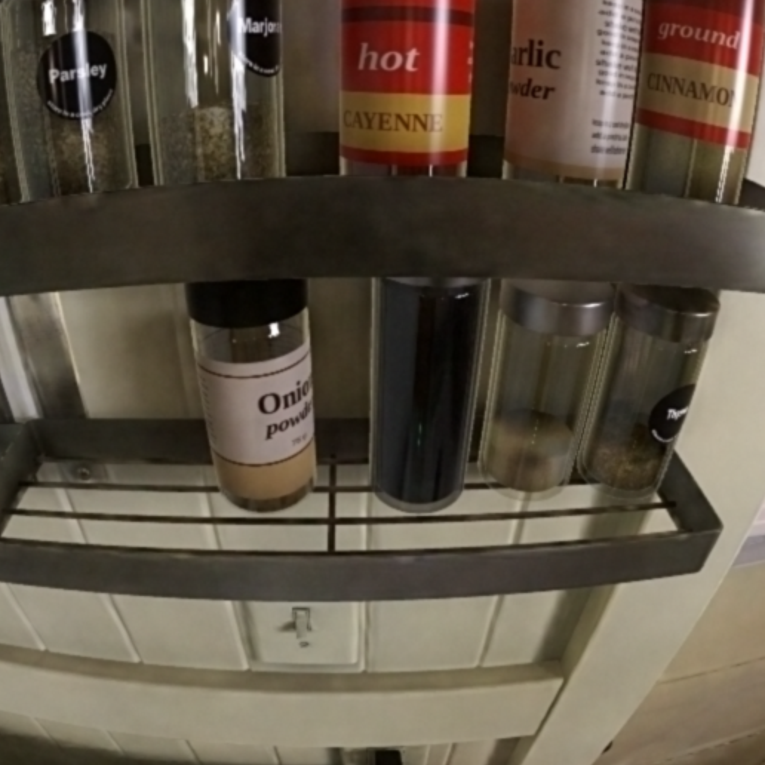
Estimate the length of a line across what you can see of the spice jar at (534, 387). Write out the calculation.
True size ≈ 4.1 cm
Opposite edges: (489, 381), (591, 395)
Size in the image = √((591 - 489)² + (395 - 381)²) = 103 px
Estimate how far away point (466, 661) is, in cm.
38.6
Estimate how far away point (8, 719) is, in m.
0.458
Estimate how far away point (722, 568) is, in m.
0.317
